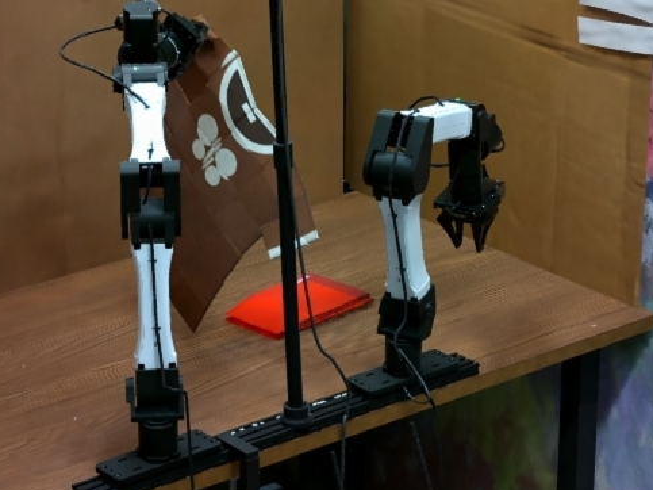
the spot at pixel <363, 154> depth (feet) ... 16.5
the spot at pixel <569, 456> camera distance (feet) ... 15.2
viewer distance to the spot at pixel <454, 310> (feet) ... 14.8
the spot at pixel <622, 62> z-depth (feet) ... 14.4
the spot at pixel <514, 450> observed depth (feet) ... 16.1
the spot at pixel <650, 268> depth (feet) ... 14.7
camera-to-spot at pixel <509, 108> distance (feet) ... 15.3
